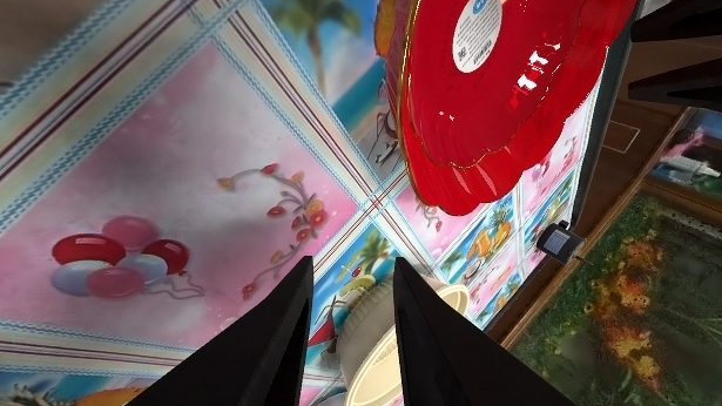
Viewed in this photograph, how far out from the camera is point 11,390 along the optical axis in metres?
0.131

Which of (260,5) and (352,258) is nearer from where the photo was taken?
(260,5)

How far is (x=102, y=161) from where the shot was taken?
111 millimetres

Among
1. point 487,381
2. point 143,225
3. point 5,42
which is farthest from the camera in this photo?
point 143,225

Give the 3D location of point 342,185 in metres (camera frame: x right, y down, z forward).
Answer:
(-0.011, -0.010, 0.190)

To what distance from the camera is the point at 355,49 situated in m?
0.149

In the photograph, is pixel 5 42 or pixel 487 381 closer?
pixel 487 381

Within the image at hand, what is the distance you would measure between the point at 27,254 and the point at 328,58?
0.438ft

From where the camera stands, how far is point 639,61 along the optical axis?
1305 mm

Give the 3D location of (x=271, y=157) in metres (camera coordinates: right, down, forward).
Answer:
(-0.042, -0.021, 0.151)

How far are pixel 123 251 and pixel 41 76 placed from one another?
0.227 ft

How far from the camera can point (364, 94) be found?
16.6 centimetres

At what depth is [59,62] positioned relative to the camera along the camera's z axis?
0.090 metres

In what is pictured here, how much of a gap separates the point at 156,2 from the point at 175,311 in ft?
0.446

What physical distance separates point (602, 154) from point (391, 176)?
4.954 ft

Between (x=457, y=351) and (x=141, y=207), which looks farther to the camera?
(x=141, y=207)

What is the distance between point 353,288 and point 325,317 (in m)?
0.032

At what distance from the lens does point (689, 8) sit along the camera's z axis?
0.474 ft

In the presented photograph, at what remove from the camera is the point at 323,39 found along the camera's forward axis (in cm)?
13.7

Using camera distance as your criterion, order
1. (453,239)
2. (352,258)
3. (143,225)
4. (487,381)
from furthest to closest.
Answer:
(453,239) → (352,258) → (143,225) → (487,381)

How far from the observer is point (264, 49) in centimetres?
12.5

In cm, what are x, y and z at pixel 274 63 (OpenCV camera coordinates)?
(-3.5, -5.6, 13.0)

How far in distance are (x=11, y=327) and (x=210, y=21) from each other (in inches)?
5.26
